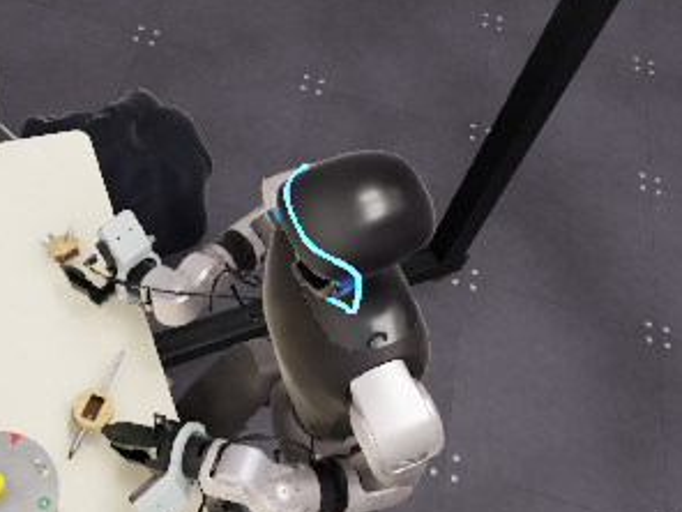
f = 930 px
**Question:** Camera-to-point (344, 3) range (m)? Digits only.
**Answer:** 2.86

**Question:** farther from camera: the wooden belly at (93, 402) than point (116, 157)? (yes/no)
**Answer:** No.

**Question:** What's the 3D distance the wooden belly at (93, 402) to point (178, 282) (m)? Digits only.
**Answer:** 0.19

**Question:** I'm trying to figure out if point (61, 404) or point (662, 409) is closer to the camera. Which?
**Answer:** point (61, 404)

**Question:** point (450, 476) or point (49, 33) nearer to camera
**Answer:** point (450, 476)

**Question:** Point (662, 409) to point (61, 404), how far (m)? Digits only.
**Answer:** 1.61

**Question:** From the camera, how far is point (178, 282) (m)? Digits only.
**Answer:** 1.14

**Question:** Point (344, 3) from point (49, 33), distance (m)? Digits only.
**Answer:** 0.92

